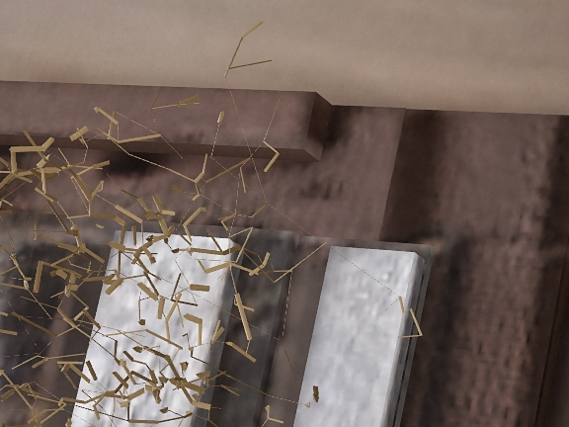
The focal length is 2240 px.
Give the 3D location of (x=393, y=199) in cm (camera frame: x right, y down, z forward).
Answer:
(3.4, -0.4, 69.5)

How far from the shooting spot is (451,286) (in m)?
0.68

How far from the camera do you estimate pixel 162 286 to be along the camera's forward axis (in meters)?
0.70

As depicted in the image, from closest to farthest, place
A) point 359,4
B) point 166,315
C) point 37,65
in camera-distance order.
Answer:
point 166,315 < point 359,4 < point 37,65

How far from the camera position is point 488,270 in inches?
26.46

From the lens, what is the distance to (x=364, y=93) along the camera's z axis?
0.74 metres

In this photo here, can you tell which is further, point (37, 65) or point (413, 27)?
point (37, 65)

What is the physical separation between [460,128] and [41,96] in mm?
150

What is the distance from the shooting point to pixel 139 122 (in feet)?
2.40

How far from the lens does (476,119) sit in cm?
69.0

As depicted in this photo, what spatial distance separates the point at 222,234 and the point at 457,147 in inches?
3.15

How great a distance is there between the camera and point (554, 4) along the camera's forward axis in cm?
72.0

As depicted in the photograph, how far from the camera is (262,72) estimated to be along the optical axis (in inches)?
30.06

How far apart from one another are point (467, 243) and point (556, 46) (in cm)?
7.9

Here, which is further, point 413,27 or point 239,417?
point 413,27

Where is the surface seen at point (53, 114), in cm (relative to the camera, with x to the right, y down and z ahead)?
(-7.7, -3.3, 75.0)

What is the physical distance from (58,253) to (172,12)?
0.344ft
